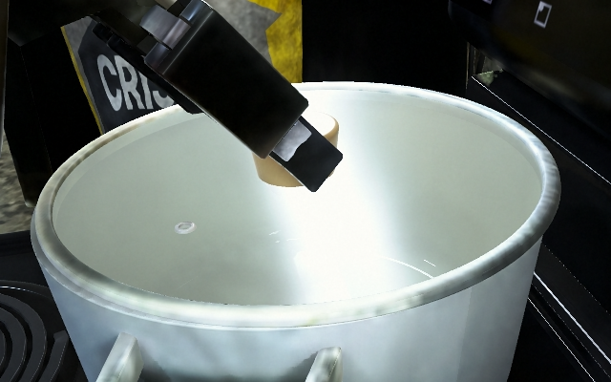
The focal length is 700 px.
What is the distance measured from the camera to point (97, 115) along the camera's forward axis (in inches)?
23.38

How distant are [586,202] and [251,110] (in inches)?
9.77

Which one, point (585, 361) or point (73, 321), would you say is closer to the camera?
point (73, 321)

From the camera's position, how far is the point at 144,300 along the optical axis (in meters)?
0.250

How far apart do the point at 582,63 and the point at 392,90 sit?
114mm

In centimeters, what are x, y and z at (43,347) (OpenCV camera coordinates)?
(-15.4, 9.2, 41.2)

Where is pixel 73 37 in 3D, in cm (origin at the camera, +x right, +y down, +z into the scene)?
(-18.6, -12.3, 56.2)

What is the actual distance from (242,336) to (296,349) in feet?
0.063

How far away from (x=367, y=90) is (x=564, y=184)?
0.134 meters

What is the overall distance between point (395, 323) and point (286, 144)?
0.080 m

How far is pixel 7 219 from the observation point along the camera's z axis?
72.3cm

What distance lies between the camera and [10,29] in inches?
9.63

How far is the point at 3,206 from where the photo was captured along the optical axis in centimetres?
75.0

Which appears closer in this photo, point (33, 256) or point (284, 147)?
point (284, 147)

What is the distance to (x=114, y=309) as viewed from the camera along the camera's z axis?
0.835 feet

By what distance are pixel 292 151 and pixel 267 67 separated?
4.7cm

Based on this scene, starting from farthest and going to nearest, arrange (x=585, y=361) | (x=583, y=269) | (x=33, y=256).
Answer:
(x=33, y=256) > (x=583, y=269) > (x=585, y=361)

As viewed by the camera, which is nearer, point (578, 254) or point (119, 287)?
point (119, 287)

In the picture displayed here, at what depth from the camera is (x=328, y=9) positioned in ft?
2.198

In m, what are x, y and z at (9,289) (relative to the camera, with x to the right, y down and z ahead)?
(-0.206, 0.069, 0.488)

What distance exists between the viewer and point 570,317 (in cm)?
41.1

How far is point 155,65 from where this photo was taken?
0.711 feet

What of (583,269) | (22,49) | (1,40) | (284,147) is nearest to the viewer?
(1,40)
